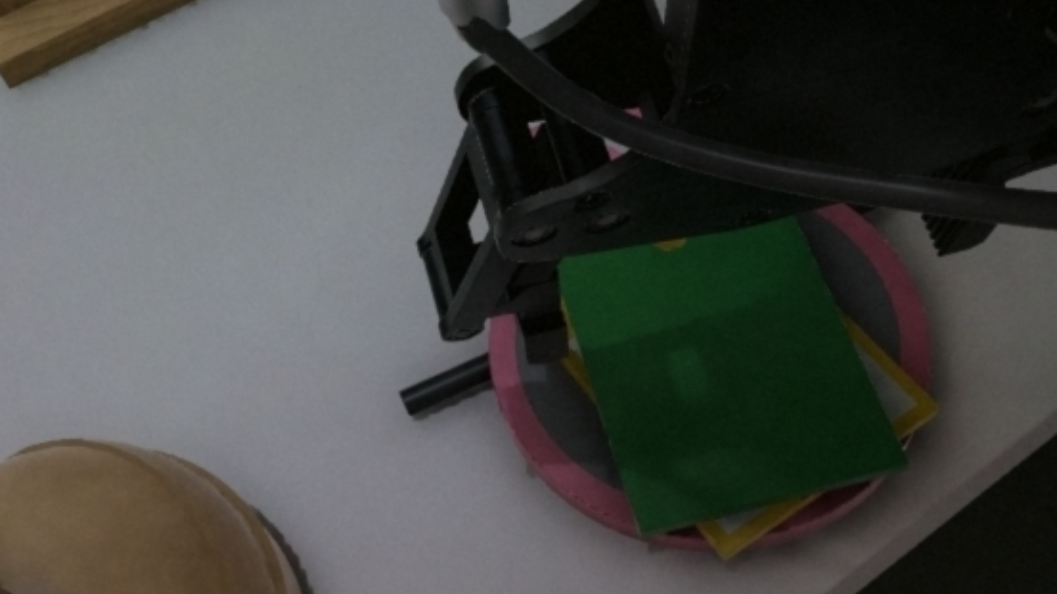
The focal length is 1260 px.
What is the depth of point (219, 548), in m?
0.24
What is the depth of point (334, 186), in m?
0.33
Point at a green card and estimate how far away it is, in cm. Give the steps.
Location: (782, 407)
Endpoints: (597, 409), (846, 327)
Apparent size = √((846 - 597)² + (409 - 327)²) = 262 px
Physical size ≈ 5.4 cm
Depth = focal length × physical size / apparent size = 1260 × 5.4 / 262 = 26.0 cm
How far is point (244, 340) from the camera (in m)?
0.31
